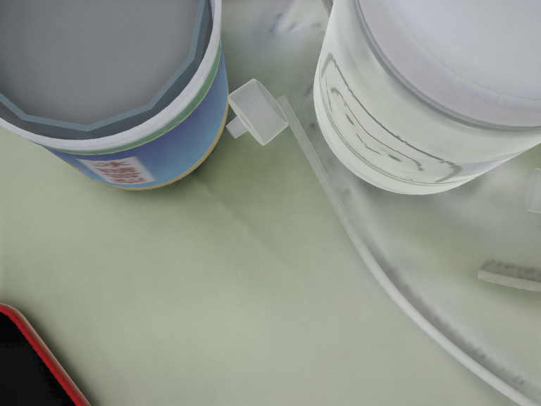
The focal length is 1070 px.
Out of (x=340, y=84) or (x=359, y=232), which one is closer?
(x=340, y=84)

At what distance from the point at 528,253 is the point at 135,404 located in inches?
5.51

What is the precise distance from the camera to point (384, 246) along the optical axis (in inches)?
14.14

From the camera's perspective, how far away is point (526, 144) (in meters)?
0.237

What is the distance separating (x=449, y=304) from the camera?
0.358m

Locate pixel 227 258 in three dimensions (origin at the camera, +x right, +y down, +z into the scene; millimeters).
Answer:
(-14, 18, 358)

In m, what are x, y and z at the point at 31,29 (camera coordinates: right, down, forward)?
(-0.058, -0.042, 0.262)

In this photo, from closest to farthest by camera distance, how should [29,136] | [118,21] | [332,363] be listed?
[29,136], [118,21], [332,363]

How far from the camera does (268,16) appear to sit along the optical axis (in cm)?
36.5

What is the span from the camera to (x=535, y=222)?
360mm

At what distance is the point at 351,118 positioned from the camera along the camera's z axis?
0.929 ft

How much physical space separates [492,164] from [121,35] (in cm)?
10.0

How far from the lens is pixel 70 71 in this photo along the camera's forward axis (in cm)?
26.1

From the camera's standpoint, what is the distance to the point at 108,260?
14.08 inches

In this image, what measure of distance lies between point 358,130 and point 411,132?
0.042 metres

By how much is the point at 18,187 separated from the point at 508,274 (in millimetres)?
166

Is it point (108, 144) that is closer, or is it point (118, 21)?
point (108, 144)
